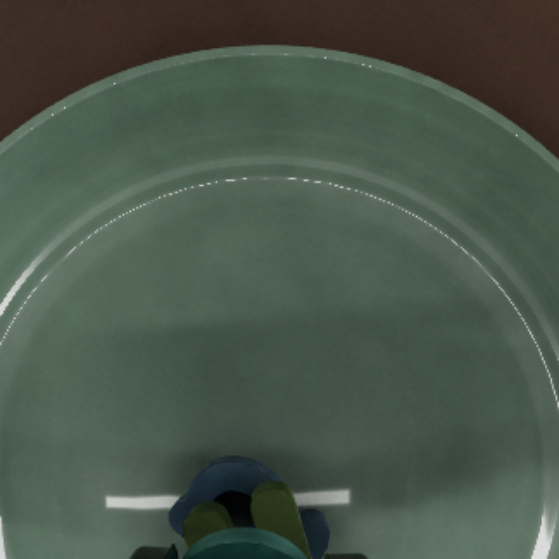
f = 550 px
Any idea how far the blue letter seen at 228,477 is from pixel 501,323? (Unit: meters) Answer in a sentence.

The direct distance between the blue letter seen at 228,477 and pixel 501,323 works out to 0.075 m.

Please tell me the depth of pixel 501,323 as seen from the camera. (Unit: meters) Answer in a sentence.

The depth at pixel 501,323 is 0.129 m.

how far between pixel 228,501 and pixel 52,439
(Unit: meters) Answer in a sentence.

A string stretched from pixel 228,501 to pixel 52,439 would measure 0.046 m.

how much further is pixel 97,12 than pixel 454,409 from the cam
(Unit: meters) Answer in a sentence.

Along the viewing axis, pixel 97,12 lies beyond pixel 454,409 by 0.025 m.

